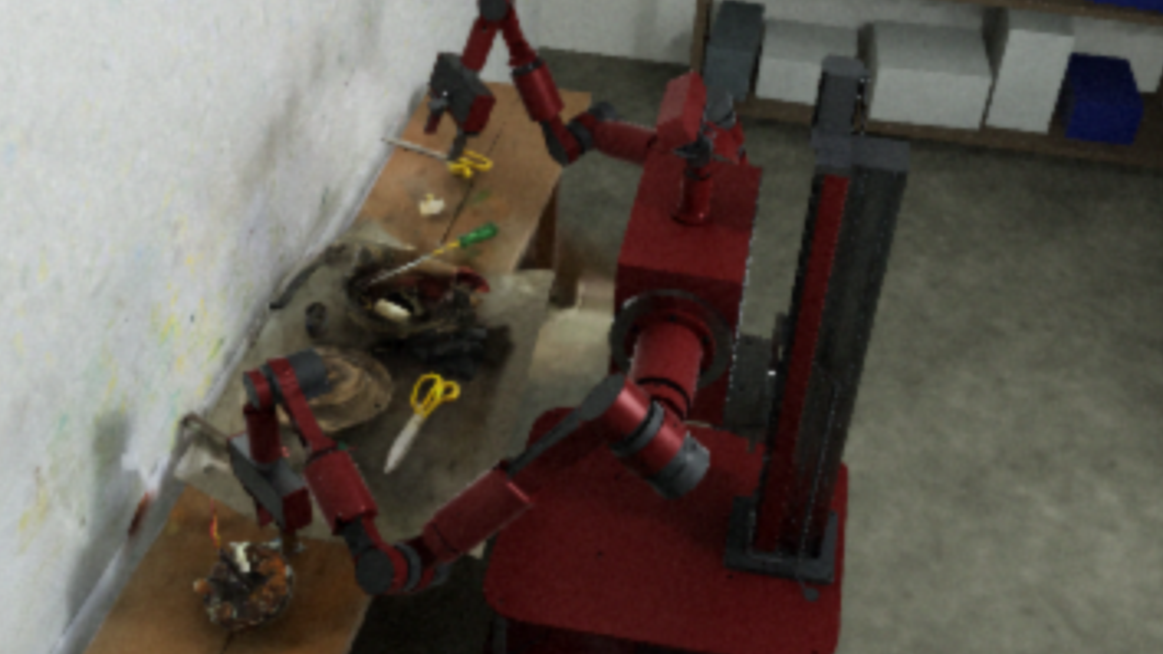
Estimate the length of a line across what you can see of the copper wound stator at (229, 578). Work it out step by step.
Actual span ≈ 11.4 cm
Endpoints: (207, 609), (255, 546)
Span in pixels = √((255 - 207)² + (609 - 546)²) = 79 px
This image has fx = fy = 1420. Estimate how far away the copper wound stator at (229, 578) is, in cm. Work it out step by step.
Depth = focal length · actual span / span in pixels = 1420 · 11.4 / 79 = 204.9 cm
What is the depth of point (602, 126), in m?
2.68
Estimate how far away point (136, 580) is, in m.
2.13
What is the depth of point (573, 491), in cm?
257.1
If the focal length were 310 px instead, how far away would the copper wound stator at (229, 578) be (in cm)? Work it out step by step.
Depth = focal length · actual span / span in pixels = 310 · 11.4 / 79 = 44.7 cm
